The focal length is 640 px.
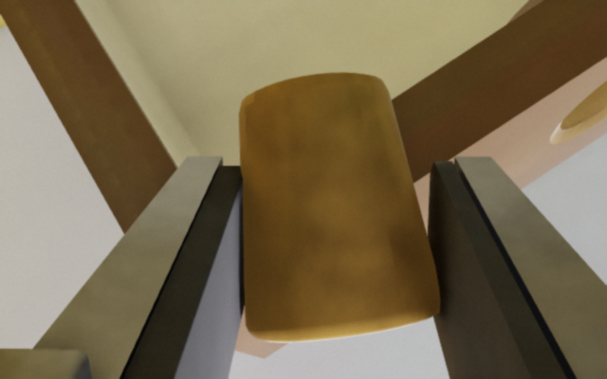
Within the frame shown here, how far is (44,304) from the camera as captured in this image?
0.34m

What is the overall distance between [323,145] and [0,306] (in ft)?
1.07

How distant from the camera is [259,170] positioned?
6.6 cm

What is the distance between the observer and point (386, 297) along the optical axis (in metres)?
0.06

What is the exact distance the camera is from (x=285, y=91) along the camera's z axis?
65mm

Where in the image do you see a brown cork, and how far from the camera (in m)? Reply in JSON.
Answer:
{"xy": [312, 198], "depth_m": 0.063}

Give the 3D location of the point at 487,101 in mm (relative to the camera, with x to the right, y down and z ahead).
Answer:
(36, -17, 127)

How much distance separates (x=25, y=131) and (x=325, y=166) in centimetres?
34.2

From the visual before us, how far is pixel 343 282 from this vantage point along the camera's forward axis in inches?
2.40

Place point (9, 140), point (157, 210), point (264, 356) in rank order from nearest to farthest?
1. point (157, 210)
2. point (264, 356)
3. point (9, 140)

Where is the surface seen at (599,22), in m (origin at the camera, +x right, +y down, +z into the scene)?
(0.059, -0.033, 0.128)

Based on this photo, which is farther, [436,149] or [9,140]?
[9,140]

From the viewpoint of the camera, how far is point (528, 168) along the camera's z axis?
17.2cm

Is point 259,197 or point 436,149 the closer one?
point 259,197

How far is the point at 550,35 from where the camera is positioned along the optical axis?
12.9cm

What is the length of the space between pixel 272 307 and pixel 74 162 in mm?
325

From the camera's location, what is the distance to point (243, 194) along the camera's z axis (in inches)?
2.74

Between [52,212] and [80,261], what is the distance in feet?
0.10
